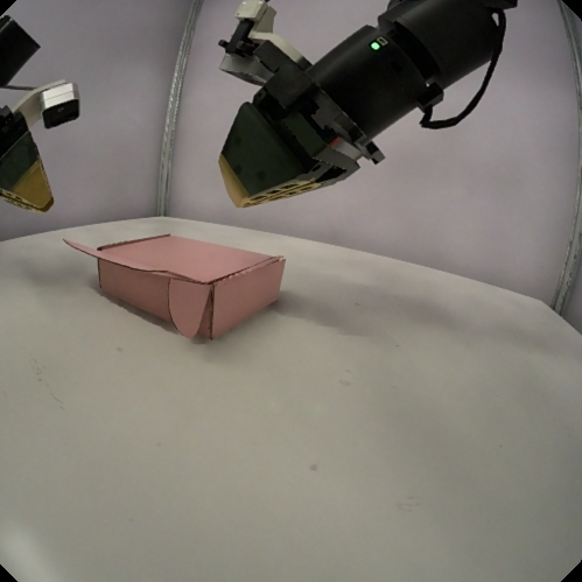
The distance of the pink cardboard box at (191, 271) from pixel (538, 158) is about 71.5 cm.
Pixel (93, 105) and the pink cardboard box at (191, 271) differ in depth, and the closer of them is the pink cardboard box at (191, 271).
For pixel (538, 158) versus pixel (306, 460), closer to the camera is pixel (306, 460).
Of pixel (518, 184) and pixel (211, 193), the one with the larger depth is pixel (211, 193).
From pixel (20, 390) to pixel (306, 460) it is 15.5 cm.
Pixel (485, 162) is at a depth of 45.1 cm.
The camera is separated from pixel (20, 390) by 9.0 cm.
